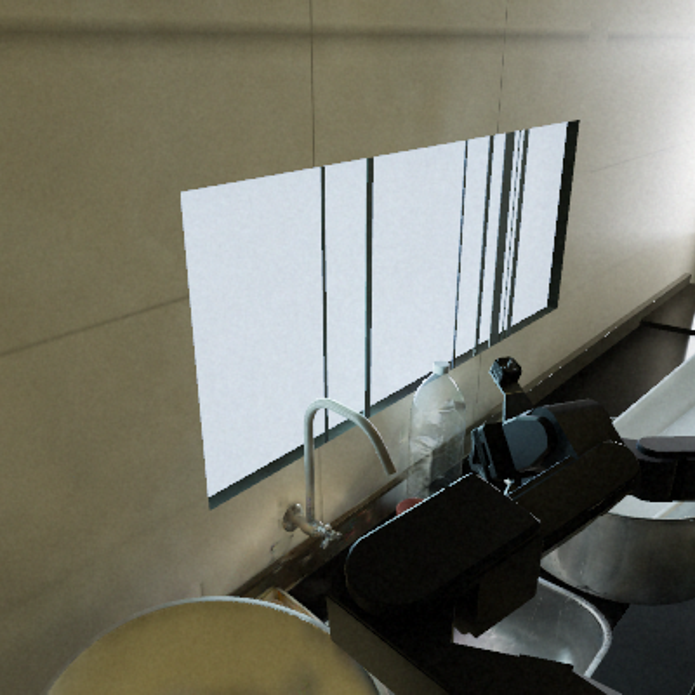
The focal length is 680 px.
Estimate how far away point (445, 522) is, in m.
0.575
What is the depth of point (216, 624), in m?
0.933
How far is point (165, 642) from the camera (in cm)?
92.8
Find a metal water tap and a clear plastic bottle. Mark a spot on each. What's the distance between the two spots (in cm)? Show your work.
Metal water tap: pixel (296, 518), depth ≈ 118.4 cm
Clear plastic bottle: pixel (433, 426), depth ≈ 129.2 cm
Difference across the image ≈ 30.5 cm
Depth difference = 129.2 − 118.4 = 10.8 cm
Distance = √(difference across the image² + depth difference²) = √(30.5² + 10.8²) = 32.4 cm
